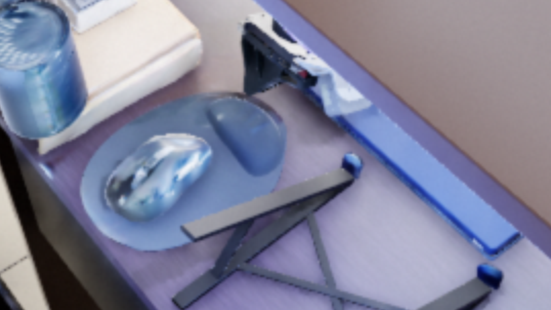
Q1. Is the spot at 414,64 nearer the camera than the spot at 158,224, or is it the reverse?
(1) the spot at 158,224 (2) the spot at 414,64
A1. 2

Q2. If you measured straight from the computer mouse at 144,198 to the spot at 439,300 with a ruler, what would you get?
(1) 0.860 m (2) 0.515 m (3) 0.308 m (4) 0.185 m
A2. 3

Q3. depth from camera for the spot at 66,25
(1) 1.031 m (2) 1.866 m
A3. 1

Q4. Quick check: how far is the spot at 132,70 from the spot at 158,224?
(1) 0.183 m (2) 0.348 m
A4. 1

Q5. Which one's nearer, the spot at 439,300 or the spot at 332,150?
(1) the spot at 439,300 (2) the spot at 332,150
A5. 1

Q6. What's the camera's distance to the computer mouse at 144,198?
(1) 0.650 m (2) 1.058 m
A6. 2

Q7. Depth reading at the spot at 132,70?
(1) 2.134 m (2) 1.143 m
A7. 2

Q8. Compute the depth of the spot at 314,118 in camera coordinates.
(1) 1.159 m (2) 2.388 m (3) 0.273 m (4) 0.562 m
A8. 1

